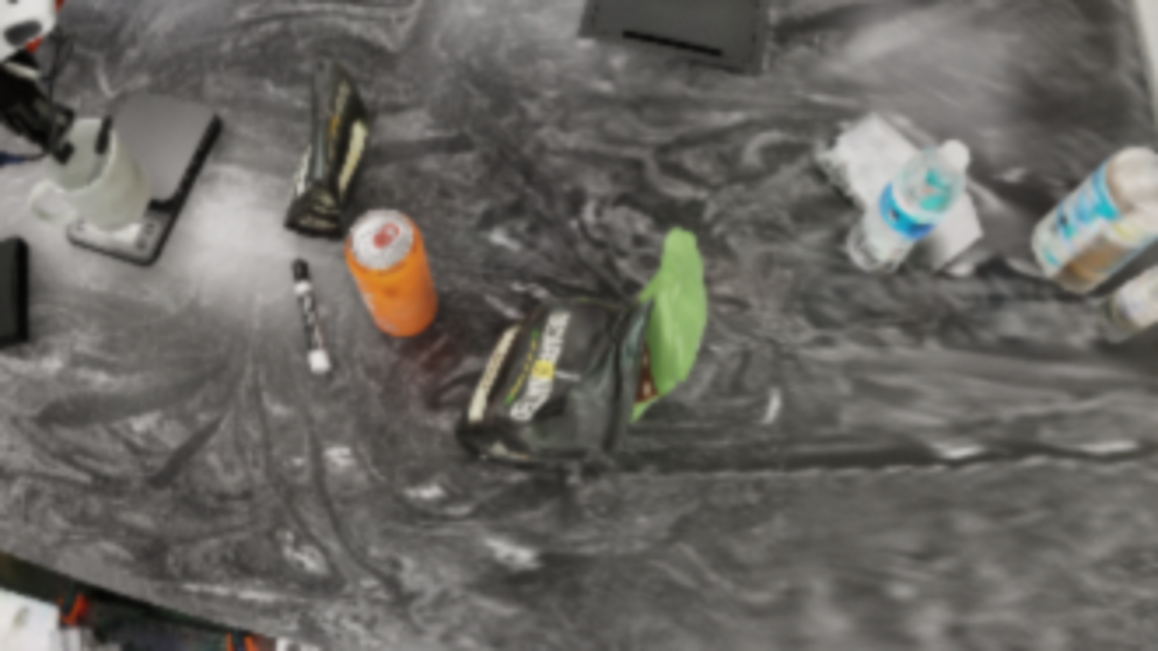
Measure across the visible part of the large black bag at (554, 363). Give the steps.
Actual span ≈ 13.3 cm
Endpoints: (554, 301), (554, 461)
Span in pixels = 461 - 301 = 160 px
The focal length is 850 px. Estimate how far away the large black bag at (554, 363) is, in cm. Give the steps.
Depth = focal length * actual span / span in pixels = 850 * 13.3 / 160 = 70.7 cm
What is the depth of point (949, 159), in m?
0.719
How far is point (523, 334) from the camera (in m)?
0.714
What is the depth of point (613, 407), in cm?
64.0
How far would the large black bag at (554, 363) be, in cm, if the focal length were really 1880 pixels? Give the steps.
Depth = focal length * actual span / span in pixels = 1880 * 13.3 / 160 = 156.3 cm
